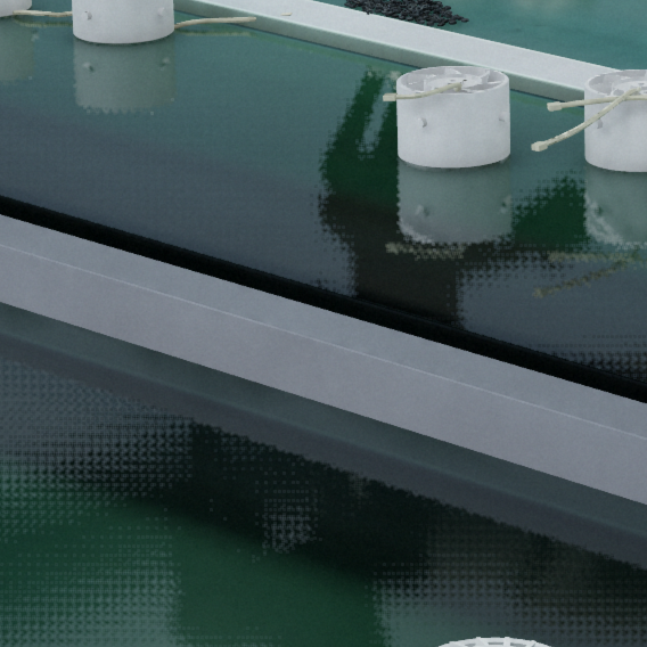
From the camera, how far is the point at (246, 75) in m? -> 2.22
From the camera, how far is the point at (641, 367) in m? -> 1.78
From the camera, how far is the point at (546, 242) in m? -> 1.94
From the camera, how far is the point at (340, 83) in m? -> 2.20
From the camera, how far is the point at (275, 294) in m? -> 1.91
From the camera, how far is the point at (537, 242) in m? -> 1.94
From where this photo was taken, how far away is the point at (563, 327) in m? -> 1.83
